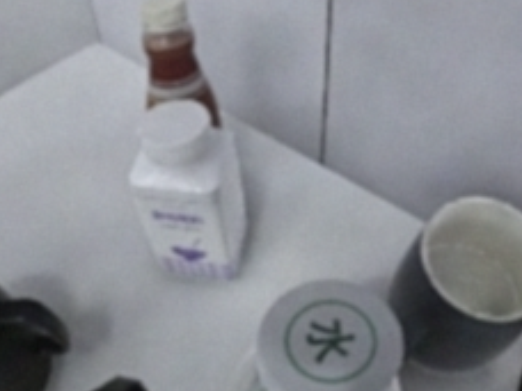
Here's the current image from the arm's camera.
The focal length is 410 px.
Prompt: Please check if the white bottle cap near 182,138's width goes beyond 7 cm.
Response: No.

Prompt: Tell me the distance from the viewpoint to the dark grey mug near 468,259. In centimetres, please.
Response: 24.0 cm.

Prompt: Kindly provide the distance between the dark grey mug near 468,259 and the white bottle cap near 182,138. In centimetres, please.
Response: 19.5 cm.

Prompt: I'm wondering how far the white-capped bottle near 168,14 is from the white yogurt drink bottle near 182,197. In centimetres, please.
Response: 11.3 cm.

